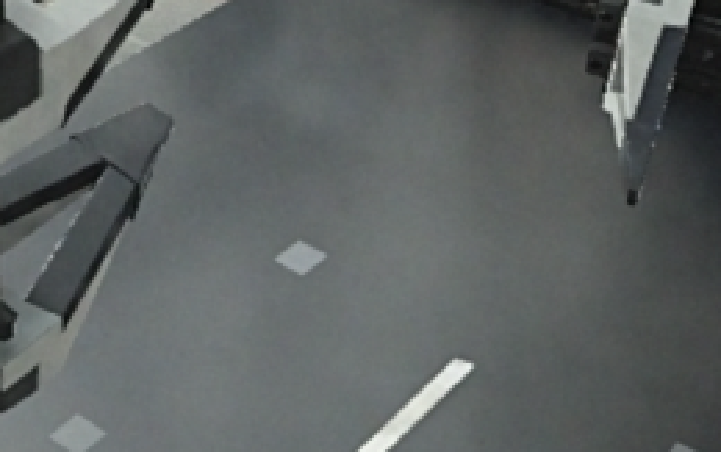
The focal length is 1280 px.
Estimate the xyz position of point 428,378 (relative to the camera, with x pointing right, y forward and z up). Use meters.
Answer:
(0.032, 0.631, -0.073)

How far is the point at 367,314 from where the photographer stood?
66.3 centimetres

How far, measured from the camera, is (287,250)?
0.70 m

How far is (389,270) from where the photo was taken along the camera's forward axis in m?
0.69

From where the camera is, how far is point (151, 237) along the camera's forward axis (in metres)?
0.70

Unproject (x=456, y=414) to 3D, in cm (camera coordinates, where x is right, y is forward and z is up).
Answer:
(4.4, 61.3, -8.8)

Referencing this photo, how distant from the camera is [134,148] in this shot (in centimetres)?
35.5

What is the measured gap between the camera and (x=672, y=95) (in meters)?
0.84

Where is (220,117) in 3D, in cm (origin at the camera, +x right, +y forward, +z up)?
(-8.7, 79.4, 6.7)

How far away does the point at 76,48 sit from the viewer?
0.25 metres

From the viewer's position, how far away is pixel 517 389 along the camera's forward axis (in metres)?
0.63

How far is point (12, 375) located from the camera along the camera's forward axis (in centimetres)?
31.4

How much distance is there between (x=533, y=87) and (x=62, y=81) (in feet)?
2.02
